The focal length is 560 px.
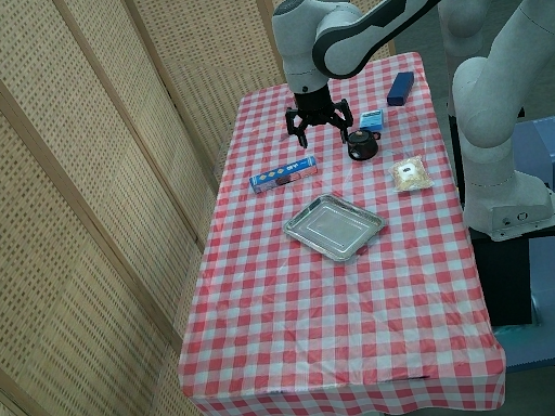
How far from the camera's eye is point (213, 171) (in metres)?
2.710

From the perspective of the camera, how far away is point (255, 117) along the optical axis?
2143 millimetres

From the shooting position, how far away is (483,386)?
1.108m

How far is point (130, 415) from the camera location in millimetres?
1630

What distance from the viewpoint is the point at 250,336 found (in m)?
1.338

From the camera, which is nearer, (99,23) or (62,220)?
(62,220)

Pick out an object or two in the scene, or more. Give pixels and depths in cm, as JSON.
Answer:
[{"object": "metal tray", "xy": [362, 226], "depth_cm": 149.9}, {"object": "black teapot", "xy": [364, 154], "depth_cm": 170.2}, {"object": "long blue cookie package", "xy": [276, 181], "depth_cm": 174.5}, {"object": "light blue box", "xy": [368, 118], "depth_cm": 184.9}]

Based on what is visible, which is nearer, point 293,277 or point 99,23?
point 293,277

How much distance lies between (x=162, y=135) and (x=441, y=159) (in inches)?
44.64

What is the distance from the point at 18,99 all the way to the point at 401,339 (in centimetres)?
107.6

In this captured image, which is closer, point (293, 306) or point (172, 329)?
point (293, 306)

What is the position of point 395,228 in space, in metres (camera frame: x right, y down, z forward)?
(0.309, 0.053, 1.462)

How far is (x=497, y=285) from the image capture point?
1448 millimetres

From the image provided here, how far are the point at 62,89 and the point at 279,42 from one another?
0.779 meters

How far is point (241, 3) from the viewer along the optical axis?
2.235m

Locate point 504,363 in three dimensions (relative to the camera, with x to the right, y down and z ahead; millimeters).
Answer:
(446, 305, 1091)

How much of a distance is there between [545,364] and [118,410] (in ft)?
4.164

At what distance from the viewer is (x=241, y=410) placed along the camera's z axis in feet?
4.156
